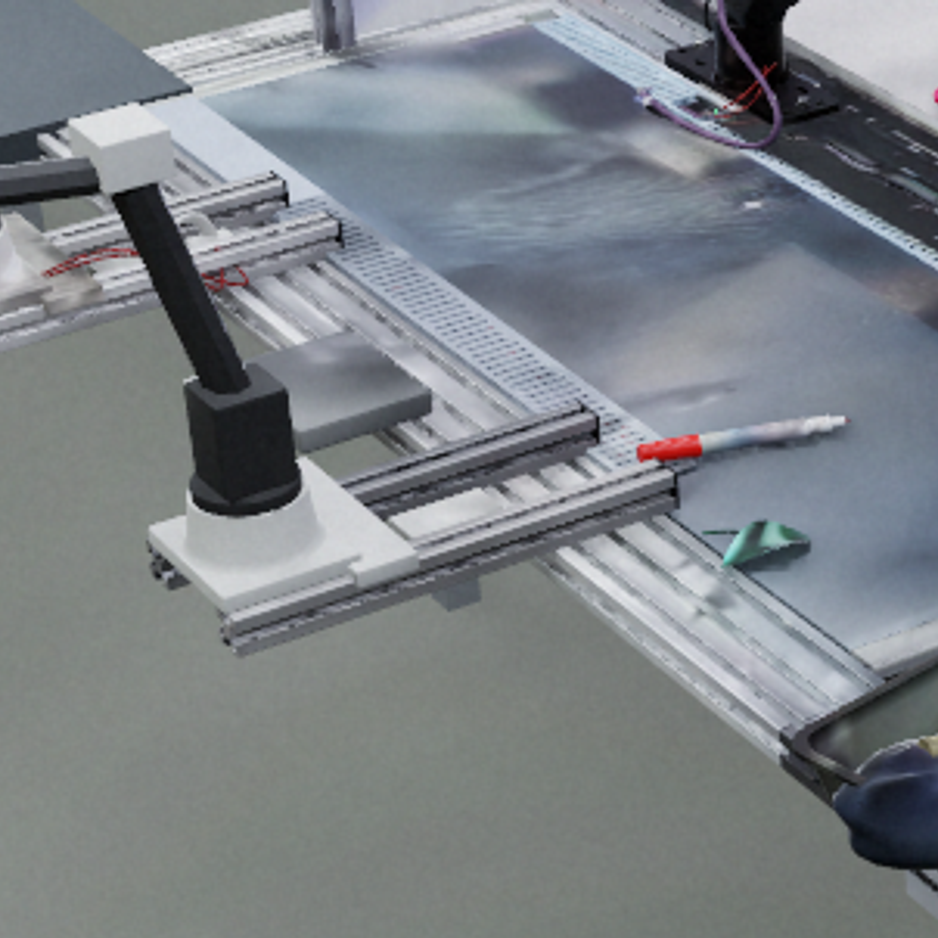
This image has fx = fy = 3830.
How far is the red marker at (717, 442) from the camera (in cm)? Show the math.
True span ≈ 15.9 cm
Edge pixels: (637, 455), (844, 423)
Span in the image = √((844 − 637)² + (455 − 423)²) = 209 px
Distance from the camera = focal length × true span ÷ span in the image = 3830 × 15.9 ÷ 209 = 291.4 cm
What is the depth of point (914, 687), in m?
2.454
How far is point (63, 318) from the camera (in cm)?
302.2
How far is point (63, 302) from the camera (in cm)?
299.6
